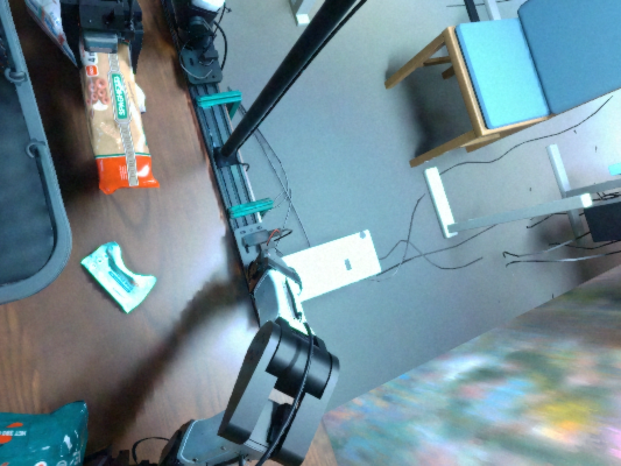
So is the surface at [20, 255] further from the camera than 60 in, would you say? (yes/no)
no
So is the surface at [186, 290] further from the camera than 80 in, would you say? (yes/no)
no
So is the light teal packet at [99, 266] further from the camera than 20 in, would you say? (yes/no)
yes
So is the surface at [168, 464] further from the camera than 40 in, would you say? (yes/no)
no
So is the surface at [510, 212] further from the camera than 120 in, would you say? (yes/no)
no
So is the surface at [259, 244] further from the camera than 50 in, would you say? (yes/no)
no
what depth is the surface at [609, 221] at
65.9 in
how far away is the surface at [110, 20] from the camera in this shot
21.0 in
